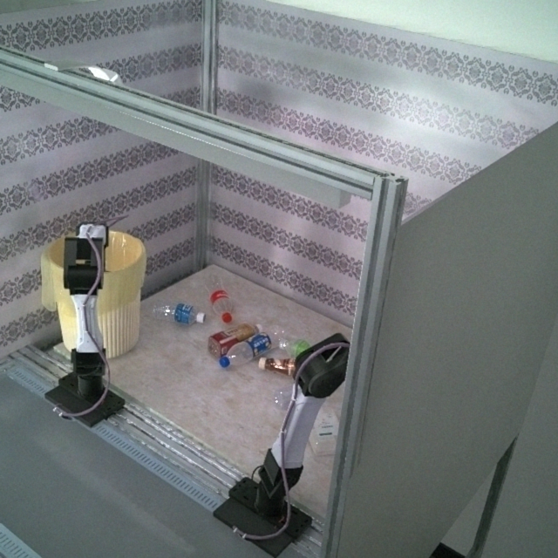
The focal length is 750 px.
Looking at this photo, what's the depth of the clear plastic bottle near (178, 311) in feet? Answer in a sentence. Looking through the camera, the clear plastic bottle near (178, 311) is about 7.6ft away.
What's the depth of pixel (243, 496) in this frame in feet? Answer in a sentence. Pixel (243, 496) sits 5.6ft from the camera.
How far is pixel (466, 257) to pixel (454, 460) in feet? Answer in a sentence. The vector from pixel (466, 257) to pixel (454, 460) has a length of 2.0ft.
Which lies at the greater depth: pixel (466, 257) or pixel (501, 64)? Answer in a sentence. Ranking pixel (466, 257) and pixel (501, 64) by depth, the farther comes out as pixel (501, 64).
